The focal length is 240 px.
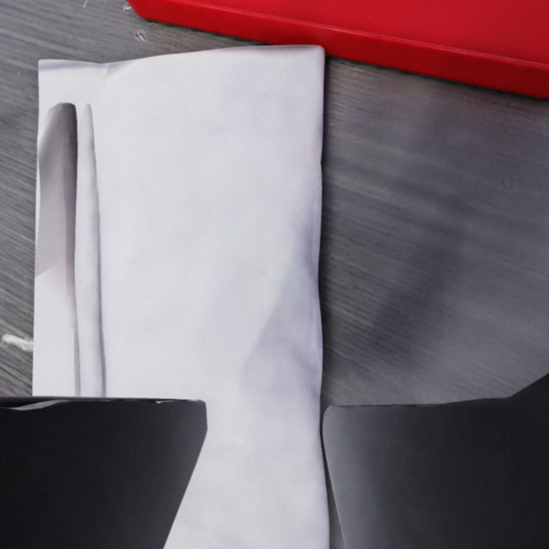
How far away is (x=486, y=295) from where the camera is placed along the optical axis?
88mm

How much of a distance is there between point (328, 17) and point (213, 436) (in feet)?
0.59

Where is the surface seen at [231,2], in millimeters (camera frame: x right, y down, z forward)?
(-19, -122, 111)

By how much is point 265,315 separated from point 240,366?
2.3 centimetres

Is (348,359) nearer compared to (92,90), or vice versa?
(348,359)

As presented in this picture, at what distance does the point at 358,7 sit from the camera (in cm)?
9.9

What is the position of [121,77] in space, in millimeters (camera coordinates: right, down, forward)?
(-70, -90, 116)

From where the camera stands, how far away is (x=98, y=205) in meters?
0.12

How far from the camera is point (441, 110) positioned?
0.09 meters

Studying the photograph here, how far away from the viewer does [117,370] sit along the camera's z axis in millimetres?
113

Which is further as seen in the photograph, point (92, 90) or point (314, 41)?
point (92, 90)

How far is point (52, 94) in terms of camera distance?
0.406 feet

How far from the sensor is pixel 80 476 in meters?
0.03

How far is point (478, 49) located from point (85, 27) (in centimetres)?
18.3

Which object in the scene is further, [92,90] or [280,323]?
[92,90]

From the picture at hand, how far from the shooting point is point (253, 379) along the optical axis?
3.90 inches

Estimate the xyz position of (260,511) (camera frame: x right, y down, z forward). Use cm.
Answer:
(-0.5, 9.5, 9.8)

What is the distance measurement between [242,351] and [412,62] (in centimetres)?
12.8

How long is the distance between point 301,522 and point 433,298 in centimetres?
10.0

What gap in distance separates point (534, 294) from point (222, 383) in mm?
123

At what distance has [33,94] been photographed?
13.7cm
